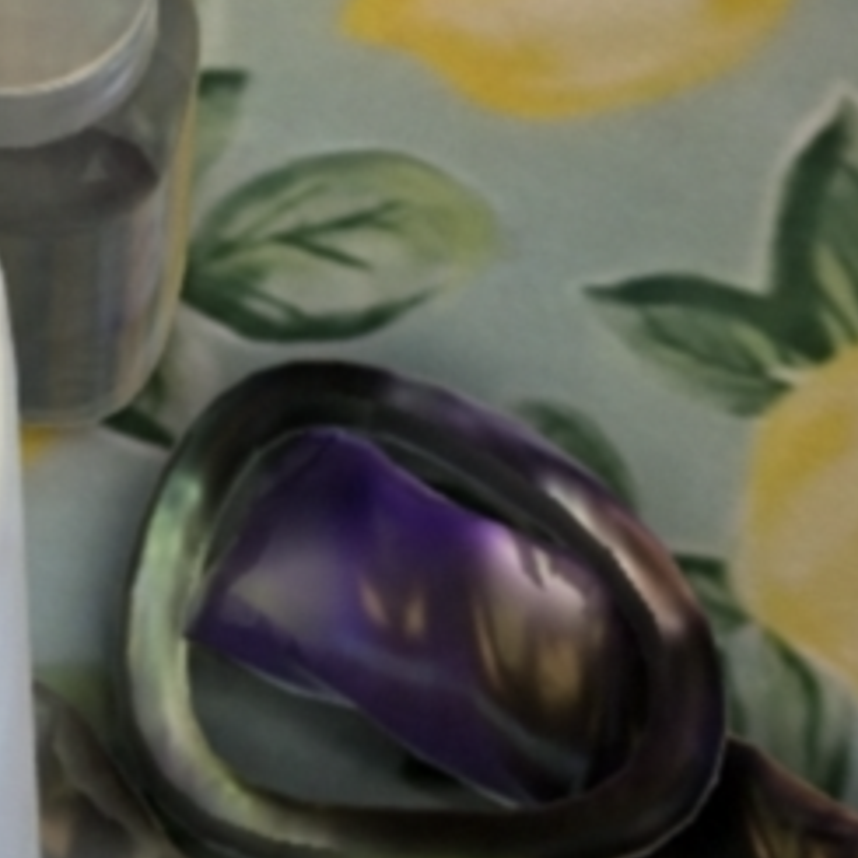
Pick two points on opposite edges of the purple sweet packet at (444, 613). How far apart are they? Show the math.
Actual size ≈ 3.5 cm
Edge pixels: (385, 728), (492, 522)
Size in the image = √((492 − 385)² + (728 − 522)²) = 232 px
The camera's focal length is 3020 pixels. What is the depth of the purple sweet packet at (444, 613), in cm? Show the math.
Depth = focal length × actual size ÷ size in the image = 3020 × 3.5 ÷ 232 = 45.6 cm
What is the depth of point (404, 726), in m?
0.449
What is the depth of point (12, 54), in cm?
40.6
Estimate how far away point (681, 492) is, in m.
0.484
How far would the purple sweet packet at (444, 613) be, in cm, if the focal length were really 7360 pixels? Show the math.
Depth = focal length × actual size ÷ size in the image = 7360 × 3.5 ÷ 232 = 111.0 cm
